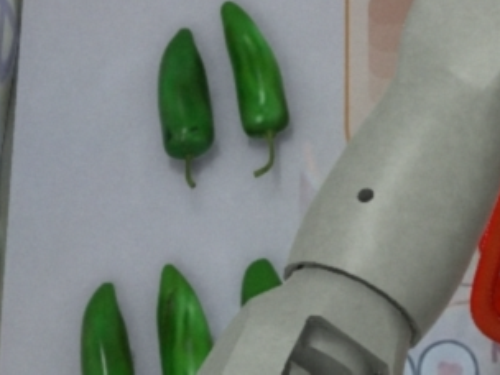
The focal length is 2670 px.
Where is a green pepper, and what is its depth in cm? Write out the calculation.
Pixel: (181, 63)
Endpoints: (158, 112), (211, 105)
Size in pixels = sqrt((211 - 158)^2 + (112 - 105)^2) = 53 px
True size ≈ 4.4 cm
Distance from the camera = focal length * true size / size in pixels = 2670 * 4.4 / 53 = 221.7 cm
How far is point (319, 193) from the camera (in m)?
1.66
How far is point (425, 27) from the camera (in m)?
1.71
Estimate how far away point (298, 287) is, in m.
1.61
